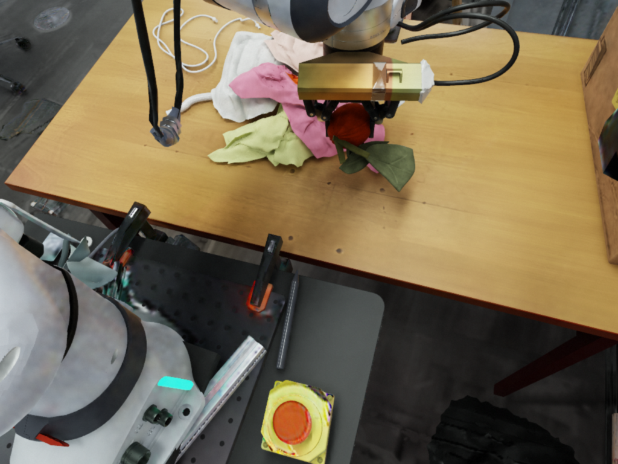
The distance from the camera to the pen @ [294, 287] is 0.595 m.
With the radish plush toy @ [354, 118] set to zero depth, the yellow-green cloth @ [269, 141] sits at 0.128 m.
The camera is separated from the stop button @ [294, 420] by 0.428 m.
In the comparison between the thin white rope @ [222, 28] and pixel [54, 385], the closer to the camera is pixel [54, 385].
